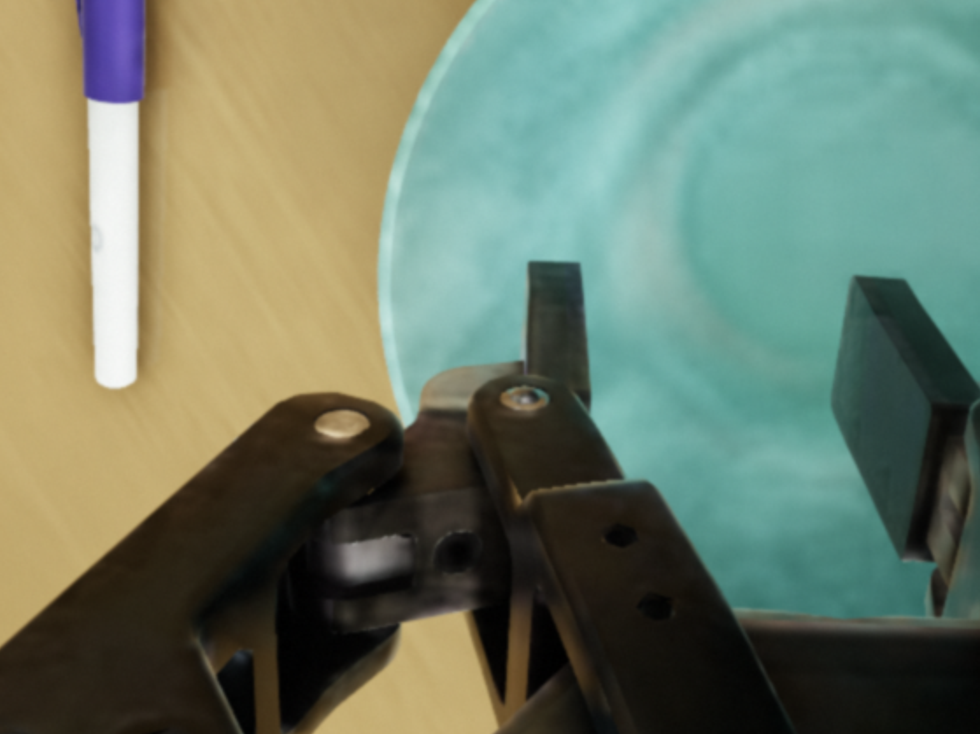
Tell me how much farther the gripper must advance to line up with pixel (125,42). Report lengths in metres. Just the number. 0.123
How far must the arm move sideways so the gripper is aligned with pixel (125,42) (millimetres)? 116 to the left
